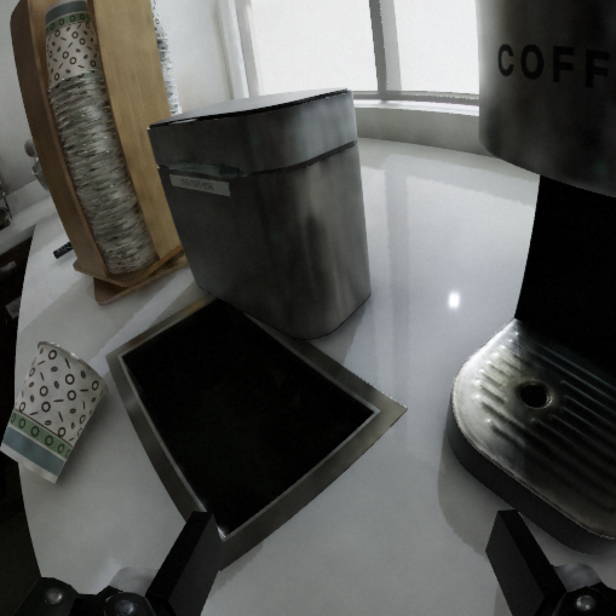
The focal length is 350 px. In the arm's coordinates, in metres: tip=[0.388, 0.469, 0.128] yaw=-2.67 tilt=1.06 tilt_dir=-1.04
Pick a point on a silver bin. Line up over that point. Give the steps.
Silver bin: at (276, 252)
Going straight down, the gripper lands at: (372, 564)
Offset right in the picture: about -0.064 m
Offset up in the picture: about 0.212 m
Picture right, in the arm's axes = (cos(yaw), sin(yaw)) = (cos(-2.67), sin(-2.67)) = (-0.891, -0.454)
Picture up, in the arm's axes = (-sin(yaw), cos(yaw)) = (0.454, -0.891)
Move = offset right * picture right + offset up * picture up = -0.064 * (-0.891, -0.454) + 0.212 * (0.454, -0.891) = (0.153, -0.160) m
New position = tip + move = (0.388, 0.469) + (0.153, -0.160) = (0.541, 0.309) m
Length of the move = sqrt(0.153^2 + (-0.160)^2) = 0.221 m
Lined up already (within 0.02 m)? 0.221 >= 0.02, so no
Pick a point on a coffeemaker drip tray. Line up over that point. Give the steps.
Coffeemaker drip tray: at (527, 442)
Going straight down, the gripper lands at: (372, 564)
Offset right in the picture: about 0.102 m
Offset up in the picture: about 0.057 m
Picture right, in the arm's axes = (cos(yaw), sin(yaw)) = (cos(-2.67), sin(-2.67)) = (-0.891, -0.454)
Picture up, in the arm's axes = (-sin(yaw), cos(yaw)) = (0.454, -0.891)
Move = offset right * picture right + offset up * picture up = 0.102 * (-0.891, -0.454) + 0.057 * (0.454, -0.891) = (-0.065, -0.097) m
New position = tip + move = (0.388, 0.469) + (-0.065, -0.097) = (0.323, 0.372) m
Length of the move = sqrt((-0.065)^2 + (-0.097)^2) = 0.117 m
Lined up already (within 0.02 m)? 0.117 >= 0.02, so no
